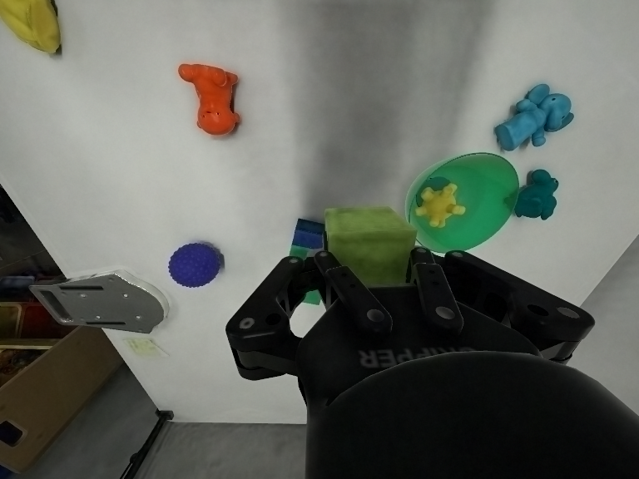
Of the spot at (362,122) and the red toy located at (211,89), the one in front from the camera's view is the red toy located at (211,89).
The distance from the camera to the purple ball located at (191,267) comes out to 35.6 centimeters.
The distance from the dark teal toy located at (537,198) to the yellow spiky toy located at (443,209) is 14.6 centimeters.
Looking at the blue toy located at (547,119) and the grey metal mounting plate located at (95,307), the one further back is the grey metal mounting plate.
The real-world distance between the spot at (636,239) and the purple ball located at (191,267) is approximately 86.5 centimeters.
